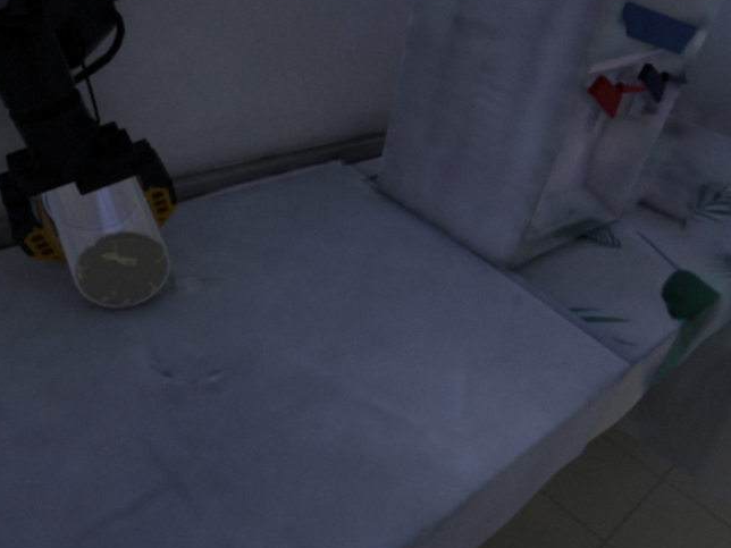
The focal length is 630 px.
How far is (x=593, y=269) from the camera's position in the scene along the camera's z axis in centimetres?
79.4

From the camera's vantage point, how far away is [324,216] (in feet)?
2.597

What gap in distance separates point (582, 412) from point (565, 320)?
0.413 feet

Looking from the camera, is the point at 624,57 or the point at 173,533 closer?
the point at 173,533

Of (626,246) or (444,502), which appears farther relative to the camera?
(626,246)

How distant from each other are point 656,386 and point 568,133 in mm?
1064

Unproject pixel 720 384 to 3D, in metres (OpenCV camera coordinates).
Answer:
(0.830, 0.263, 1.508)

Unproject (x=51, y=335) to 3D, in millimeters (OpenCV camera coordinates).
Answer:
(-275, 54, 536)

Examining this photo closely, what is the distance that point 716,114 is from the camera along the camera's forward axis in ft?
4.497

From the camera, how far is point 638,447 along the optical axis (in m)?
1.677

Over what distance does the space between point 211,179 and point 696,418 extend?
4.467ft

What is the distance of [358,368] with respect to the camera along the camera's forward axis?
0.569m

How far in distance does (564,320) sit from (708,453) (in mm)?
1155

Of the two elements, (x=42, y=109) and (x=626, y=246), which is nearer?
(x=42, y=109)

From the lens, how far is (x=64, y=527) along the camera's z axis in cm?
39.1

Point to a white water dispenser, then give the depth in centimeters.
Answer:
[604,48], 63.4 centimeters

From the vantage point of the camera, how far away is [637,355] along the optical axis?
660 mm

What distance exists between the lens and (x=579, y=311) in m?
0.711
